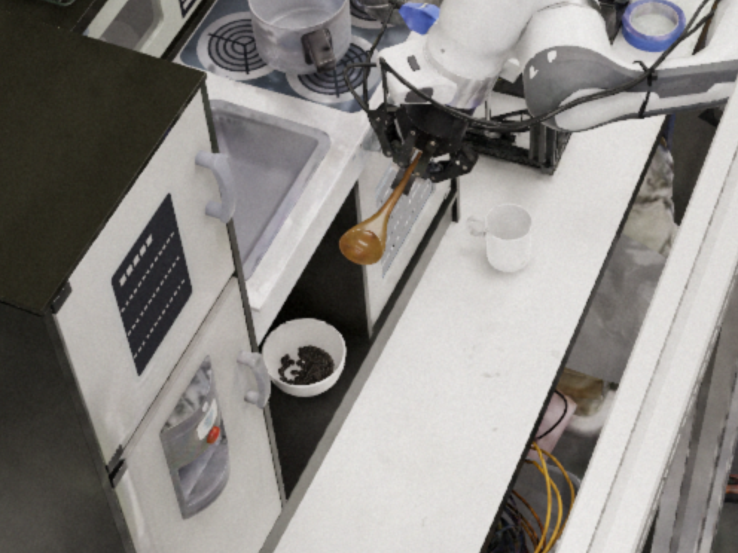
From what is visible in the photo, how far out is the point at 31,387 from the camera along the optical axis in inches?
64.93

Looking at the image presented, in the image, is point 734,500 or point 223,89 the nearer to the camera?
point 223,89

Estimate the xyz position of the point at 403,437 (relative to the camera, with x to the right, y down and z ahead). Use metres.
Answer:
(0.049, 0.227, 2.475)

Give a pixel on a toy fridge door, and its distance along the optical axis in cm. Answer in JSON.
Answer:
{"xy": [180, 510], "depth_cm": 197.3}

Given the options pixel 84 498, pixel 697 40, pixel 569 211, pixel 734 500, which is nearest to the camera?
pixel 84 498

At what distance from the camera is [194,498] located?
1980 mm

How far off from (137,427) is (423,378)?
0.795 metres

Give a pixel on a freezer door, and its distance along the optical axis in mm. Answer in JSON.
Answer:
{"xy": [158, 247], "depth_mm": 1704}

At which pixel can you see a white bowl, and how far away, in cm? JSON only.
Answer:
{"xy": [317, 333], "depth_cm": 246.4}

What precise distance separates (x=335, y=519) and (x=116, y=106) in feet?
2.981

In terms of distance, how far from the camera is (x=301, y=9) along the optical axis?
2.261 meters

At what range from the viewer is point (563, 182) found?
2.745 metres

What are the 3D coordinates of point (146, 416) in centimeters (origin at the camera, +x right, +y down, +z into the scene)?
(-23.0, 14.5, 181.7)

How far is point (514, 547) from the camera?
2688mm

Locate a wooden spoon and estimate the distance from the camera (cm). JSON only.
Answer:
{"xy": [365, 247], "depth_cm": 200.9}

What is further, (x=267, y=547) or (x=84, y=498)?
(x=267, y=547)

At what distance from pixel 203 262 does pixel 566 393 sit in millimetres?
1233

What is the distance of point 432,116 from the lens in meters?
1.927

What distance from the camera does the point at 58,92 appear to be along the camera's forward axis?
1.678 metres

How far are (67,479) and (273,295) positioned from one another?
1.273 ft

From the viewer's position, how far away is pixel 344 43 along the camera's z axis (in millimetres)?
2190
